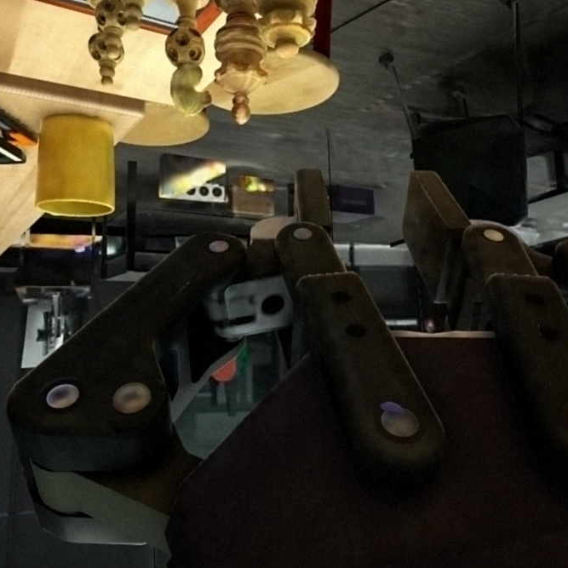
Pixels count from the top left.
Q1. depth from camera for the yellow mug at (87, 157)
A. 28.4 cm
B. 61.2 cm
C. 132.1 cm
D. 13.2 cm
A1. B

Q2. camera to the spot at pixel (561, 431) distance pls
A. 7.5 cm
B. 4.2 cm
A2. A

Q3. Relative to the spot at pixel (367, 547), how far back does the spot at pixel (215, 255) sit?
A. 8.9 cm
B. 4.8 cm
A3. B

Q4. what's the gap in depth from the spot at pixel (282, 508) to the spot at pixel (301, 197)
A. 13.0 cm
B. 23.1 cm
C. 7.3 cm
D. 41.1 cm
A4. C

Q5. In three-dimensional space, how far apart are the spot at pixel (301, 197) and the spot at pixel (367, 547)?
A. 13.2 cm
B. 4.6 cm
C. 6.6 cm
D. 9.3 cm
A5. D

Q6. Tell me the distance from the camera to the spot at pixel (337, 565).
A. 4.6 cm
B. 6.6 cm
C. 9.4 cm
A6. B

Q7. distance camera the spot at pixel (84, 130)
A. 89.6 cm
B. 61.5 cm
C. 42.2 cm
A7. B

